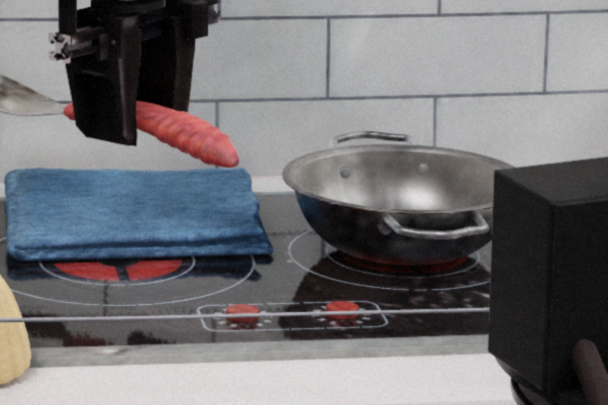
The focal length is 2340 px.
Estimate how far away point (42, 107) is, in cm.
95.8
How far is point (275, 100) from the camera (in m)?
1.04
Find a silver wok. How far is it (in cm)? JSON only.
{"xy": [449, 223], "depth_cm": 88.4}
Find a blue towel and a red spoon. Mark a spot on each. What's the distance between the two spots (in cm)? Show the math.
Blue towel: pixel (101, 202), depth ~ 96.0 cm
Red spoon: pixel (207, 137), depth ~ 89.4 cm
Gap across the image ~ 5.1 cm
Depth gap = 96.0 - 89.4 = 6.6 cm
Distance = sqrt(gap across the image**2 + depth gap**2) = sqrt(5.1**2 + 6.6**2) = 8.3 cm
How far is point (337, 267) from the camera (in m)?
0.91
